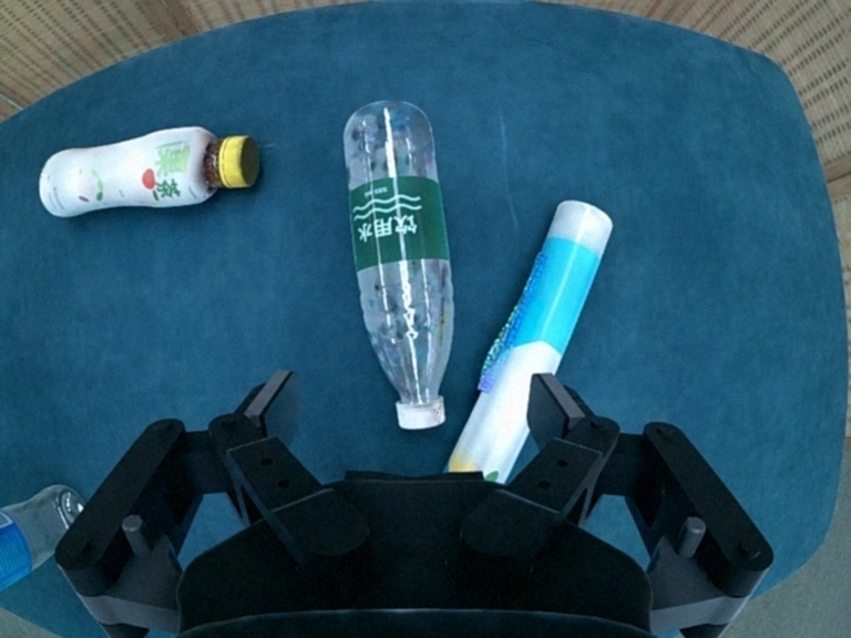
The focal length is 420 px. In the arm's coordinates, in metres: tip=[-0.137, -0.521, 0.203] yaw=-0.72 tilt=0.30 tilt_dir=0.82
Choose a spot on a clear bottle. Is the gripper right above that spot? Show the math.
Clear bottle: pixel (420, 343)
Spot straight below the gripper: (412, 367)
Gap right in the picture ≈ 0.005 m
Gap up in the picture ≈ 0.016 m
Picture right, in the arm's axes = (cos(yaw), sin(yaw)) = (cos(-0.72), sin(-0.72)) = (0.752, -0.659)
Picture up, in the arm's axes = (-sin(yaw), cos(yaw)) = (0.659, 0.752)
Move = gap right * picture right + gap up * picture up = 0.005 * (0.752, -0.659) + 0.016 * (0.659, 0.752) = (0.014, 0.009) m
Goal = tip + move = (-0.137, -0.521) + (0.014, 0.009) = (-0.123, -0.512) m
Length of the move = sqrt(0.014^2 + 0.009^2) = 0.017 m
Lined up (within 0.02 m)? 0.017 < 0.02, so yes
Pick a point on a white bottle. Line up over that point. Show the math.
White bottle: pixel (101, 171)
Spot straight below the gripper: (412, 367)
Gap right in the picture ≈ -0.257 m
Gap up in the picture ≈ 0.149 m
Picture right, in the arm's axes = (cos(yaw), sin(yaw)) = (cos(-0.72), sin(-0.72)) = (0.752, -0.659)
Picture up, in the arm's axes = (-sin(yaw), cos(yaw)) = (0.659, 0.752)
Move = gap right * picture right + gap up * picture up = -0.257 * (0.752, -0.659) + 0.149 * (0.659, 0.752) = (-0.095, 0.281) m
Goal = tip + move = (-0.137, -0.521) + (-0.095, 0.281) = (-0.232, -0.240) m
Length of the move = sqrt((-0.095)^2 + 0.281^2) = 0.297 m
Lined up to begin with (within 0.02 m)? 0.297 >= 0.02, so no
